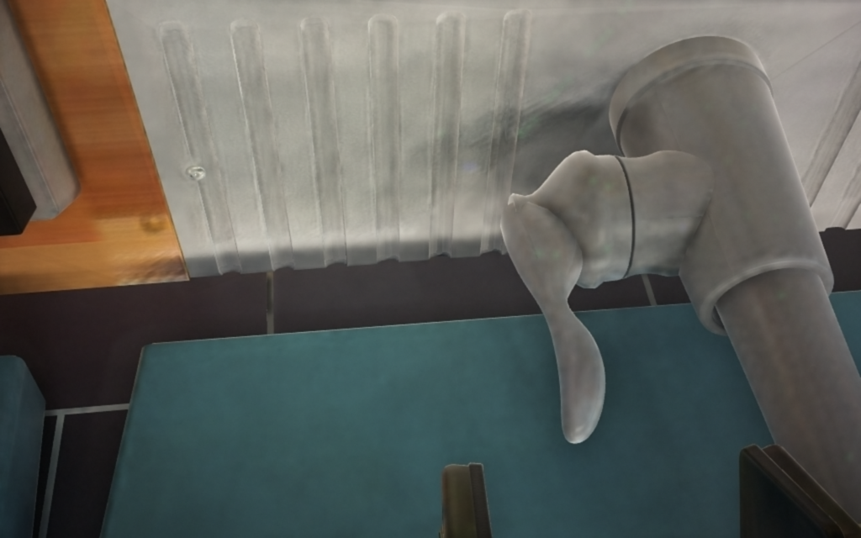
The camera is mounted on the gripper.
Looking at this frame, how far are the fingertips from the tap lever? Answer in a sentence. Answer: From the end effector fingertips to the tap lever it is 86 mm.
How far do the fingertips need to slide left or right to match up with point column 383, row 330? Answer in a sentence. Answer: The left-right offset of point column 383, row 330 with respect to the end effector is 45 mm left.
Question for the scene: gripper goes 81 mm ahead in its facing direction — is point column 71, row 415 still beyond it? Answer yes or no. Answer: Yes.
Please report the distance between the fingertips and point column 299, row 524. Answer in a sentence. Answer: The separation between the fingertips and point column 299, row 524 measures 90 mm.
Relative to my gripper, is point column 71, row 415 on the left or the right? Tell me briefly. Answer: Point column 71, row 415 is positioned to the gripper's left.
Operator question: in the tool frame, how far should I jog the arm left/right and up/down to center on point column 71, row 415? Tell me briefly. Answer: Move 142 mm left and 29 mm down.
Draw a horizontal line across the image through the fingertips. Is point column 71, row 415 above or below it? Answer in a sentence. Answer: In the image, point column 71, row 415 is above the fingertips.
